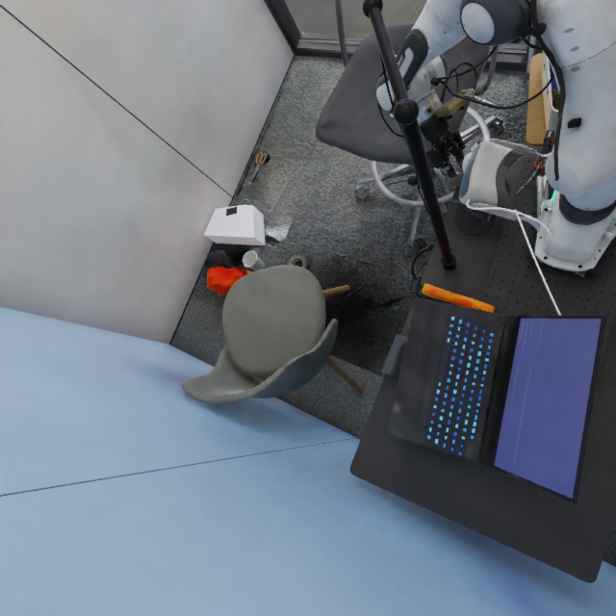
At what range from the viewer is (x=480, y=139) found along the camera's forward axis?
2.08 metres

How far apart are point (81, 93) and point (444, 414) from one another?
5.684ft

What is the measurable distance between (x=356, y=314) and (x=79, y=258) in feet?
4.19

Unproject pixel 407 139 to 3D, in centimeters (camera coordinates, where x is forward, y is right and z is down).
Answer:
(68.1, 15.6, -26.5)

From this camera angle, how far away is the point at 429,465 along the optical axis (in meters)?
1.16

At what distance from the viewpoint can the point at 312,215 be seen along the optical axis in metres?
2.35

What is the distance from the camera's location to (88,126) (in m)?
1.73

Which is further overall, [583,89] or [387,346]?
[387,346]

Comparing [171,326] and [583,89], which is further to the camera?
[171,326]

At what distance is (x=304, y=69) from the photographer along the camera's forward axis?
102.53 inches

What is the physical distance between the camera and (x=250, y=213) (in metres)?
2.36

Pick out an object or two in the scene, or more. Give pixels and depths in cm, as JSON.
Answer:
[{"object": "laptop", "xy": [536, 360], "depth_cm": 94.2}, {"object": "grey office chair", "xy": [354, 128], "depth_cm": 149.8}, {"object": "armchair", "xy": [289, 301], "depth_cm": 172.7}, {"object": "white carton", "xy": [232, 223], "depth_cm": 239.7}]

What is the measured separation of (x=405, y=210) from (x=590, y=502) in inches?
58.48

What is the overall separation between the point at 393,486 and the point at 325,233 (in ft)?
4.69

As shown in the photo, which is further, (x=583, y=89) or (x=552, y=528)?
(x=552, y=528)

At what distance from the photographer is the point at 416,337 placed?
3.622 feet

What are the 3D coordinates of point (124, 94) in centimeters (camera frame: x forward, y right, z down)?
(181.8, -76.9, -89.4)

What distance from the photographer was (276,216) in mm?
2443
